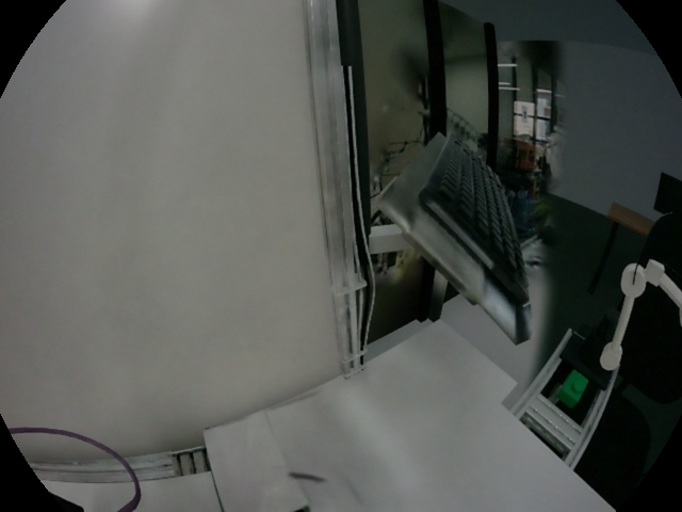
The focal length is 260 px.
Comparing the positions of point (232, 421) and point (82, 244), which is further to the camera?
point (232, 421)

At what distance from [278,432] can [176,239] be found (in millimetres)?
347

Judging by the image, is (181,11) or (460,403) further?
(460,403)

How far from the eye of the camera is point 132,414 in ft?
0.87

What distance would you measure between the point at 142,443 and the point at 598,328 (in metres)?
0.96

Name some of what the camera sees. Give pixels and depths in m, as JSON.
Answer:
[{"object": "computer keyboard", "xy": [468, 210], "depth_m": 0.214}]

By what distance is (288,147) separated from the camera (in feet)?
0.85

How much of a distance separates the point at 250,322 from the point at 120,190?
232 millimetres

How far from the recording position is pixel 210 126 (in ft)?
0.69

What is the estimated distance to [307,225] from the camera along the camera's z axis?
1.016 feet

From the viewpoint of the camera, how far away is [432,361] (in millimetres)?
472

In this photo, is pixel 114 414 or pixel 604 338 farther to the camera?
pixel 604 338

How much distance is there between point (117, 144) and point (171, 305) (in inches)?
7.54

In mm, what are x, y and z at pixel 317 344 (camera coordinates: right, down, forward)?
(-39, 143, 405)

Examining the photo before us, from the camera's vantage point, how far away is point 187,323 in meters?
0.28

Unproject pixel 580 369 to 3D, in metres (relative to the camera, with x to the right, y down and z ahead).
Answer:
(0.544, 0.258, 0.367)

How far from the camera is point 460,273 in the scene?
0.19 metres

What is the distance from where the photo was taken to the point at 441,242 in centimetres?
20.1
